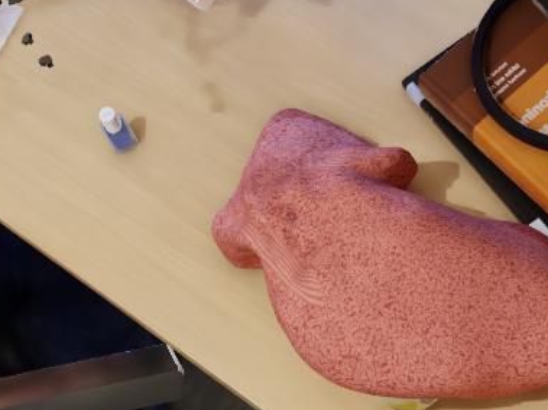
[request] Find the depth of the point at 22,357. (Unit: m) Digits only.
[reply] 2.41
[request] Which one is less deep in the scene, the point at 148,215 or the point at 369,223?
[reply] point at 369,223
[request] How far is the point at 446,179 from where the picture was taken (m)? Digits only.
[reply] 1.74
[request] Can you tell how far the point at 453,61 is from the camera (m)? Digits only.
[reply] 1.72
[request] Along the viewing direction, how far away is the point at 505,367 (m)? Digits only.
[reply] 1.55
